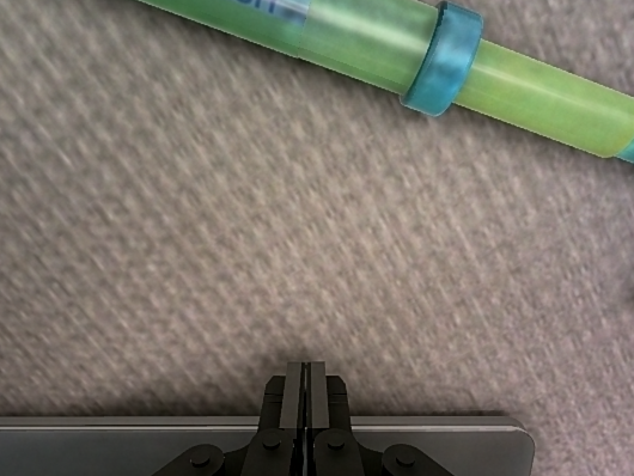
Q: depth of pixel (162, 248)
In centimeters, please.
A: 16.7 centimeters
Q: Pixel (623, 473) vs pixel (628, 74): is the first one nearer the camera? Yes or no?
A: no
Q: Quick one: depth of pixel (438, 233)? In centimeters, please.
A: 16.7 centimeters
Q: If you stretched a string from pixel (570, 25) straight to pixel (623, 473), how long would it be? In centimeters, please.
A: 18.7 centimeters
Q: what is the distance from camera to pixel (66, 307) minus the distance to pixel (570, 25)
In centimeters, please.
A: 2.4 centimeters
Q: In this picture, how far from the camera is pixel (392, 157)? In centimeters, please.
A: 16.0 centimeters
